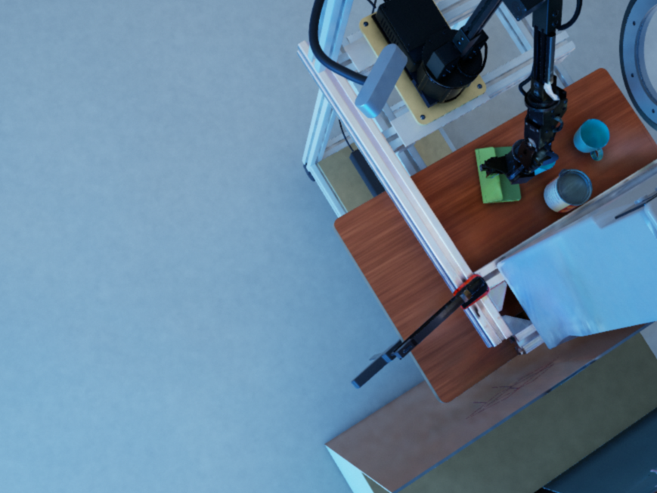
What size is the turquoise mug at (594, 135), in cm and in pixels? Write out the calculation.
Actual size ≈ 6.0 cm
Edges: (584, 152), (603, 122)
Size in pixels = √((603 - 584)² + (152 - 122)²) = 36 px
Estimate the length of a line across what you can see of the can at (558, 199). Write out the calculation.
Actual size ≈ 6.1 cm
Edges: (548, 183), (566, 212)
Size in pixels = √((566 - 548)² + (212 - 183)²) = 34 px
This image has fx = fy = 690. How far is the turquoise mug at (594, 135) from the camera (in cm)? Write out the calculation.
Distance from the camera = focal length × actual size / size in pixels = 690 × 6.0 / 36 = 115.0 cm
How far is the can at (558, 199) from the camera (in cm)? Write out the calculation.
Distance from the camera = focal length × actual size / size in pixels = 690 × 6.1 / 34 = 123.8 cm
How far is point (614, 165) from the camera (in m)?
1.278
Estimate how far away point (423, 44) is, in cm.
116.0
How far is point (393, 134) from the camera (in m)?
1.196
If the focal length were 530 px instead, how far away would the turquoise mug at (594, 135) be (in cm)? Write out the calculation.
Distance from the camera = focal length × actual size / size in pixels = 530 × 6.0 / 36 = 88.3 cm
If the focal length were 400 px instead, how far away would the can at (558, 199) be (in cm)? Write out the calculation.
Distance from the camera = focal length × actual size / size in pixels = 400 × 6.1 / 34 = 71.8 cm
